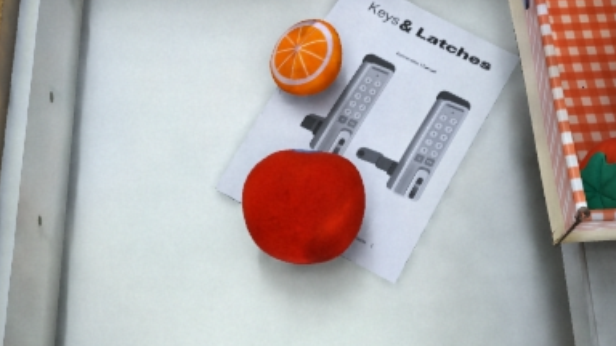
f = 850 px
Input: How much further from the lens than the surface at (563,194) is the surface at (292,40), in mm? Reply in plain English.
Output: The range offset of the surface at (292,40) beyond the surface at (563,194) is 260 millimetres.
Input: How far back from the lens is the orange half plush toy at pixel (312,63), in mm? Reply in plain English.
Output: The depth of the orange half plush toy at pixel (312,63) is 609 millimetres.
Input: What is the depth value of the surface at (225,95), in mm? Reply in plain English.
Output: The distance between the camera and the surface at (225,95) comes out to 652 millimetres.
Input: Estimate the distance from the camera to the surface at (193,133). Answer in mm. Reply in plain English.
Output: In this image, the depth of the surface at (193,133) is roughly 639 millimetres.
